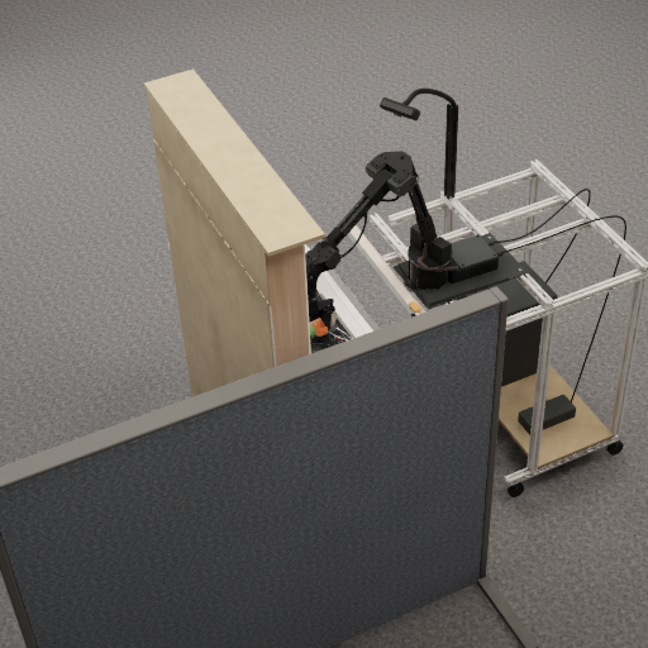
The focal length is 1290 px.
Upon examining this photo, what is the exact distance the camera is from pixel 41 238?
4.083 m

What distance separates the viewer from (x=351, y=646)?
294.3 centimetres

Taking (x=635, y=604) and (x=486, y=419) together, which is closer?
(x=486, y=419)

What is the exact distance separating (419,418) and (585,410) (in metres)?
0.913

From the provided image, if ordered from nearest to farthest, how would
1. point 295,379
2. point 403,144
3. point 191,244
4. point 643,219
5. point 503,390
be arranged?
point 295,379 → point 191,244 → point 503,390 → point 643,219 → point 403,144

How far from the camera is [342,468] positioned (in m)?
2.550

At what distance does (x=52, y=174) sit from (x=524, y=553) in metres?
2.134

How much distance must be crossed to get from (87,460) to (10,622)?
989 mm

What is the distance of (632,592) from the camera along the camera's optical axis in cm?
302.2

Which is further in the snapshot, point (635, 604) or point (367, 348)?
point (635, 604)

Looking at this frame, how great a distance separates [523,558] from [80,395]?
1.292 metres

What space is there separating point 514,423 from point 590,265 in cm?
79.0

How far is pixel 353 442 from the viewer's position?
2515mm

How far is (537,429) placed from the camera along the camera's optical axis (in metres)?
3.100

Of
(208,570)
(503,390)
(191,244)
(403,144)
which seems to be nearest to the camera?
(208,570)

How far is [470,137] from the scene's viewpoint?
14.462 ft

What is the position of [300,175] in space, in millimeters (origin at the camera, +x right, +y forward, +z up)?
(-78, 4282, 493)

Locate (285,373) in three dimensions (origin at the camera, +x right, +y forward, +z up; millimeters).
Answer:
(-70, 2329, -90)

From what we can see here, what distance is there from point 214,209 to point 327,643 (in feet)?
3.421

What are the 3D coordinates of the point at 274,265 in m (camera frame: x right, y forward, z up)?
(-0.091, 2.351, 0.107)

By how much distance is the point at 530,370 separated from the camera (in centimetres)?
341.6

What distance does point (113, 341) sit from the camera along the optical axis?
3.721 m

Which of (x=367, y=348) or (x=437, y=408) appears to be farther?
(x=437, y=408)
